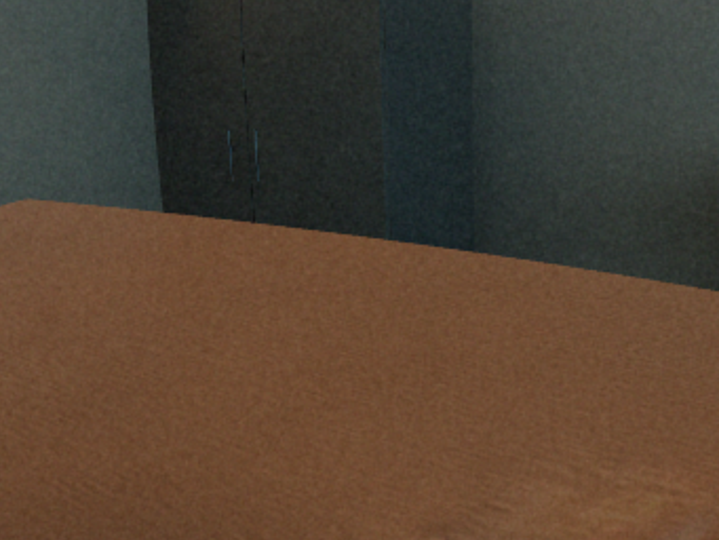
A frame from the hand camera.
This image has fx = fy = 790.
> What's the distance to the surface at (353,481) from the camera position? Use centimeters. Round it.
35 centimeters
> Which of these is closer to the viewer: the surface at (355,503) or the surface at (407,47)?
the surface at (355,503)
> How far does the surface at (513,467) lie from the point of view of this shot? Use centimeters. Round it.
35 centimeters
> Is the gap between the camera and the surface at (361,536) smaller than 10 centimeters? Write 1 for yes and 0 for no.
0
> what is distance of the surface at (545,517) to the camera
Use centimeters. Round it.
31 centimeters
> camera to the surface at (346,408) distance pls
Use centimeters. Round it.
43 centimeters
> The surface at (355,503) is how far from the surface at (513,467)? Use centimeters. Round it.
8 centimeters
